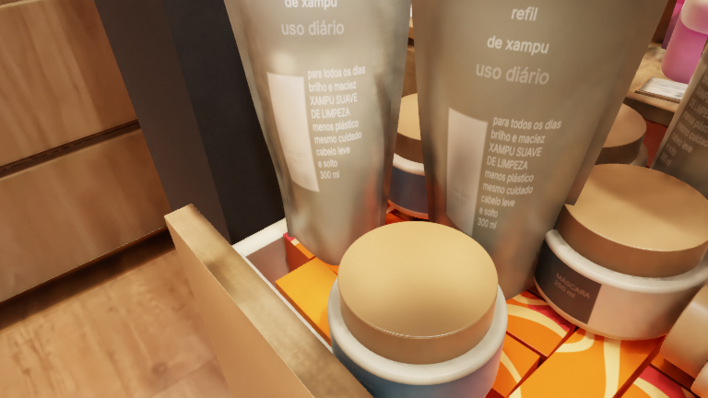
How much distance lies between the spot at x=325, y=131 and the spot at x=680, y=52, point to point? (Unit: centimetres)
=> around 28.1cm
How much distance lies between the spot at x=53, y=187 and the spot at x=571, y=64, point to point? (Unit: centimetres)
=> around 94.0cm
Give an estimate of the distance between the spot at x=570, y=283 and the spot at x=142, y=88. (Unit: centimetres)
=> around 43.1cm
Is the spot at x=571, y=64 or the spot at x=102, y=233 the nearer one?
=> the spot at x=571, y=64
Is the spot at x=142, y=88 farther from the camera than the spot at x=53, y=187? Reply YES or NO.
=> NO
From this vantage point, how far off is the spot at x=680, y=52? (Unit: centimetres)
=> around 37.1cm
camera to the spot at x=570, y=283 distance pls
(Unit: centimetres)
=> around 27.1cm
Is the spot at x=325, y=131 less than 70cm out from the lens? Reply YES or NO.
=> YES
